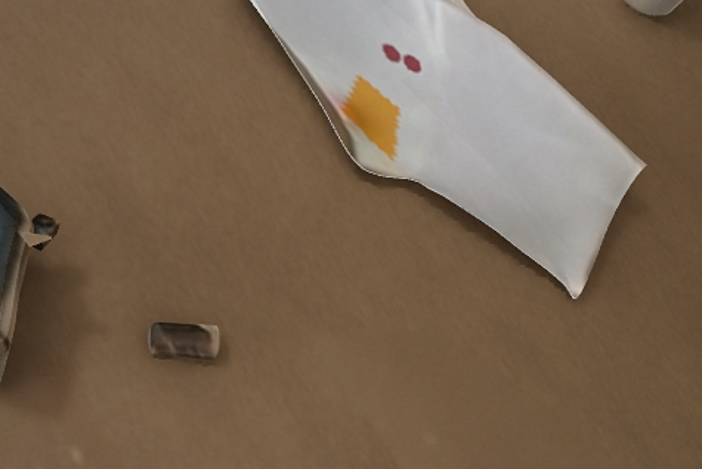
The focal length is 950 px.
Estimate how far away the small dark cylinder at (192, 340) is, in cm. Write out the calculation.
Real size ≈ 2.8 cm
Edges: (149, 338), (219, 342)
Size in the image = √((219 − 149)² + (342 − 338)²) = 70 px
Depth = focal length × real size / size in the image = 950 × 2.8 / 70 = 38.0 cm
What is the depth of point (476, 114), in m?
0.493
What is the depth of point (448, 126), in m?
0.486
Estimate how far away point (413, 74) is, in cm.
49.6
